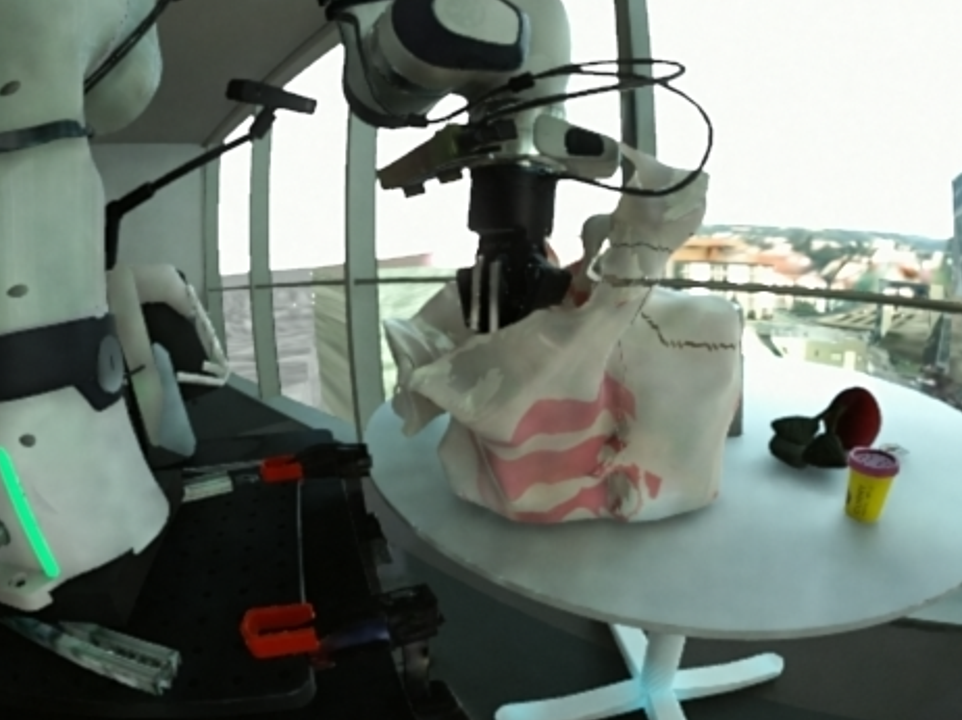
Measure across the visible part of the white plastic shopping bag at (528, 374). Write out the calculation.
Physical span: about 27.2 cm
Edge pixels: (391, 401), (741, 333)
Span in the image = sqrt((741 - 391)^2 + (401 - 333)^2) = 357 px
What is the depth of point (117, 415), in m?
0.200
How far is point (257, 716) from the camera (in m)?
0.151
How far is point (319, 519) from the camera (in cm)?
35.0
